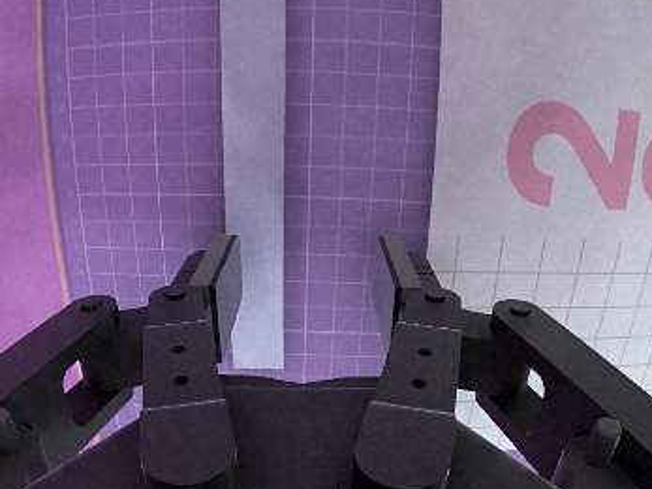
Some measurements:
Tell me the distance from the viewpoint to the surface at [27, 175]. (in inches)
6 inches.
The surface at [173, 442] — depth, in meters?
0.06 meters.
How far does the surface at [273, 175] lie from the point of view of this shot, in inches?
6 inches.
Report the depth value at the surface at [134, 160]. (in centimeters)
16 centimeters.
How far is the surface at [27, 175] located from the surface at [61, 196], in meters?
0.02 meters.
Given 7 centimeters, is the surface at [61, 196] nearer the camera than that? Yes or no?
No.
